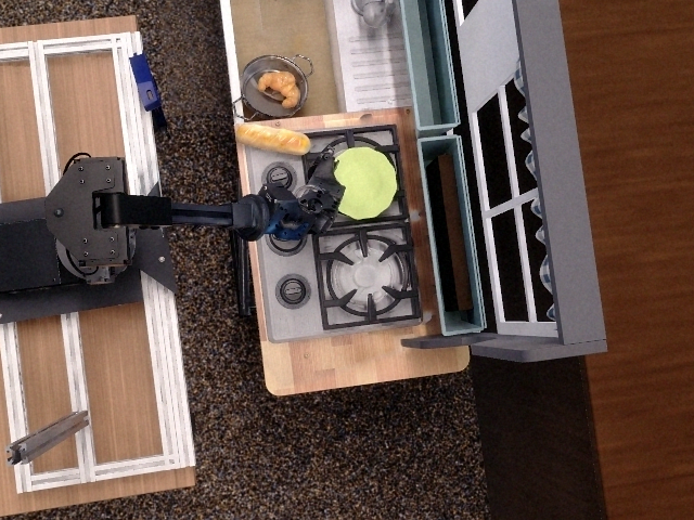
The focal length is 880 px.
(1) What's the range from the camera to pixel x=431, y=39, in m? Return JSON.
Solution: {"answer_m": 1.17}
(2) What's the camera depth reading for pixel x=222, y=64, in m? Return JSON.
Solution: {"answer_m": 1.78}
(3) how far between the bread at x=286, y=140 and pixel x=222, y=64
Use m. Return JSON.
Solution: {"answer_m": 0.64}
